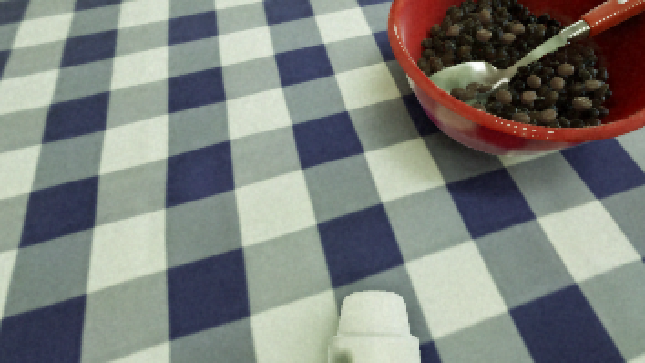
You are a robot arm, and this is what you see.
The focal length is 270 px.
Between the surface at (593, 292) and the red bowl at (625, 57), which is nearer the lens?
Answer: surface at (593, 292)
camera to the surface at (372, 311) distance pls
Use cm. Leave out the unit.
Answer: 10.6
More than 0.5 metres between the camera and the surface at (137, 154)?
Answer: Nope.
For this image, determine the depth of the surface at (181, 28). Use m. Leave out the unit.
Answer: 0.297
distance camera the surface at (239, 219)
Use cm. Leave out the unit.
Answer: 18.2
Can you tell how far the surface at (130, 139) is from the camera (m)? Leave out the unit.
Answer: 0.233
